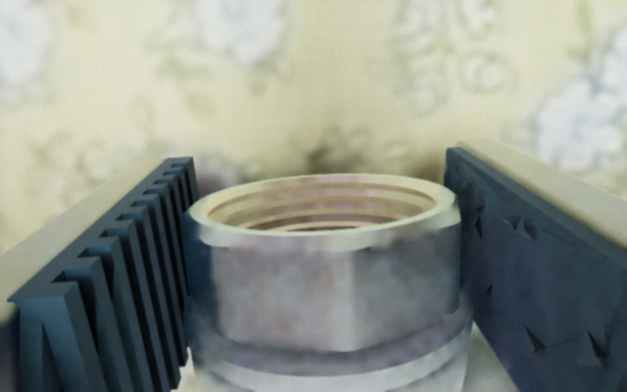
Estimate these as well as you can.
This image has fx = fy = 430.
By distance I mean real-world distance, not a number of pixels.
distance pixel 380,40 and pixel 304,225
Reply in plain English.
4.2 centimeters
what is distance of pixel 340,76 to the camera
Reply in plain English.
8.8 centimeters or so.
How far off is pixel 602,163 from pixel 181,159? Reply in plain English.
Around 8.9 centimeters, point to point.
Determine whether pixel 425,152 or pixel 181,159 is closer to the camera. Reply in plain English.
Pixel 181,159 is nearer.
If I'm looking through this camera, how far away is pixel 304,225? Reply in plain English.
The depth is 7.5 centimeters.
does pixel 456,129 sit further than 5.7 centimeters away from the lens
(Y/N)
Y.
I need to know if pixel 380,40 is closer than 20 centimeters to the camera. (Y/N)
Y.
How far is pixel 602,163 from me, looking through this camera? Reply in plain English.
The depth is 9.5 centimeters.
